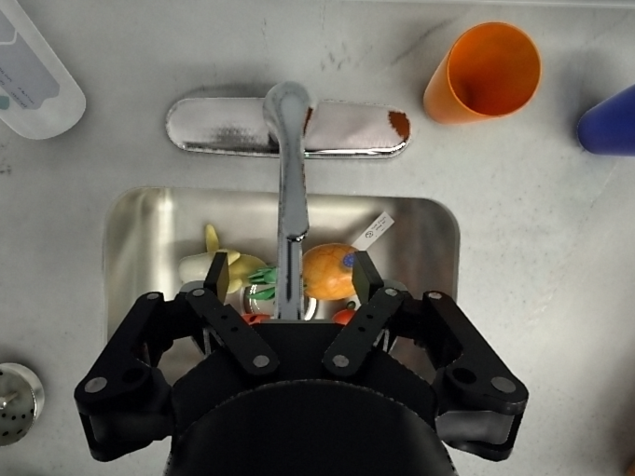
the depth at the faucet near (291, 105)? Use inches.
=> Estimated at 9.6 inches.
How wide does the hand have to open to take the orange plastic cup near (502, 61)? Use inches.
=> The orange plastic cup near (502, 61): about 3.0 inches.
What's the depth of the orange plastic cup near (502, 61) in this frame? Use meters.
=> Maybe 0.309 meters.
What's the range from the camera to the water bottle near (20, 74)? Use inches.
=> Maybe 10.8 inches.
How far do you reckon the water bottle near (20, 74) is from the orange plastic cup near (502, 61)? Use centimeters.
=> It comes to 41.6 centimeters.
